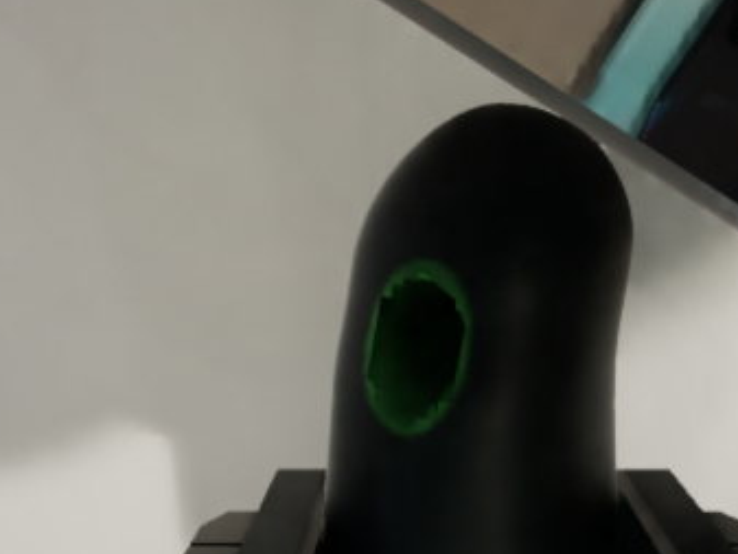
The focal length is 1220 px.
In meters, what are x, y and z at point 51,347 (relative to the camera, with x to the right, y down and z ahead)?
(-0.050, 0.011, 0.194)

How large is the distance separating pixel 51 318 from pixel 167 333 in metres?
0.018

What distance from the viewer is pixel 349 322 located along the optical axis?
4.37 inches

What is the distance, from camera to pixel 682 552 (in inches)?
4.10

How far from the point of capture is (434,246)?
0.105m

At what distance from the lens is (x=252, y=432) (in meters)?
0.196

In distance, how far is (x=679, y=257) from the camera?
7.09 inches

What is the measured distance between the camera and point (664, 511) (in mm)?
116

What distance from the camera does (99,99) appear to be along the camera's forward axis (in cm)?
18.1

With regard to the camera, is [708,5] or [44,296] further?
[708,5]

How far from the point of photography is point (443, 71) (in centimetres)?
17.4

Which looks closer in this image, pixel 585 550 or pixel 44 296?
pixel 585 550

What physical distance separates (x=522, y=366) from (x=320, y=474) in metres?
0.035

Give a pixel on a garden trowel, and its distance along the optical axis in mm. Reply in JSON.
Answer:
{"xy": [513, 244], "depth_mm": 103}

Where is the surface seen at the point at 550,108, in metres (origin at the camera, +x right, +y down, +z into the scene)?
(0.026, -0.025, 0.176)

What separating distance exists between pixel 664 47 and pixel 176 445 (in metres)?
0.740

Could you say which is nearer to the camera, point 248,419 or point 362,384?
point 362,384

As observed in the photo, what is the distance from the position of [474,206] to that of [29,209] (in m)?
0.102
